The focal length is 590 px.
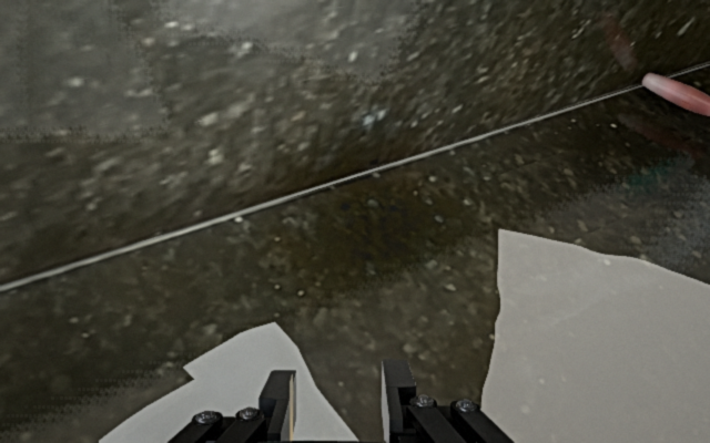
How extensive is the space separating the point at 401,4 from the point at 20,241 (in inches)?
11.05

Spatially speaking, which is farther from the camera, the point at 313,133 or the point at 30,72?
the point at 313,133

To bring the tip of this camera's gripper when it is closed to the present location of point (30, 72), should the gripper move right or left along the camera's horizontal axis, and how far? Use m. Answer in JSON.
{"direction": "left", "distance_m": 0.152}

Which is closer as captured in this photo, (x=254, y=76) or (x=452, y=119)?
(x=254, y=76)

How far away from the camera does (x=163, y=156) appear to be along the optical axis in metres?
0.37

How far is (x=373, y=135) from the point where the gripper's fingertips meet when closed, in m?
0.32

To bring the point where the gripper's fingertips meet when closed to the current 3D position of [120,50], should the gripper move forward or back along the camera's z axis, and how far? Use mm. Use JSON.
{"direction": "forward", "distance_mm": 128}

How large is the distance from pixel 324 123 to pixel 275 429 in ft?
1.03

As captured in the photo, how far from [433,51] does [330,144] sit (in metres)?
0.10

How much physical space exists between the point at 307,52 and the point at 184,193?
129 mm

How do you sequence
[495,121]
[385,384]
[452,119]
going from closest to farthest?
[385,384] → [452,119] → [495,121]

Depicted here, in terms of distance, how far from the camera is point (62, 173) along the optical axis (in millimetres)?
338

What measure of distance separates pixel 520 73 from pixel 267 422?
441 mm

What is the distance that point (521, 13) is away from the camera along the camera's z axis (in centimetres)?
44.9

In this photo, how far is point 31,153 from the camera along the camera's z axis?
317mm

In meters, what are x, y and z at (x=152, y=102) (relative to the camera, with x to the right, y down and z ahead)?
(-0.115, -0.068, 0.333)

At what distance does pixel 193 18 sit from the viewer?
307 millimetres

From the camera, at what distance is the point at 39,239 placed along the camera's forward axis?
1.205ft

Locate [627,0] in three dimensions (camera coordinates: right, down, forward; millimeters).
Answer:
(238, -194, 513)

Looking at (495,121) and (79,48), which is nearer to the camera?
(79,48)

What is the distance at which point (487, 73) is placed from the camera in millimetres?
486

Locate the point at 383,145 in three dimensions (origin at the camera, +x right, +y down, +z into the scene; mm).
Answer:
(23, -63, 486)

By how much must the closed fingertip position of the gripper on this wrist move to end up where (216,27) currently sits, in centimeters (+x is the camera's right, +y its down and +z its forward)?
(-7.0, -15.5, 14.7)

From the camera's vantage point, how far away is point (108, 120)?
327 mm

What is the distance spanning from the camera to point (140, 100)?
0.33 m

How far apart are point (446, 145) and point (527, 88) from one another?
0.09 m

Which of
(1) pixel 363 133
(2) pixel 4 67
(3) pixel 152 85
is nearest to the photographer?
(2) pixel 4 67
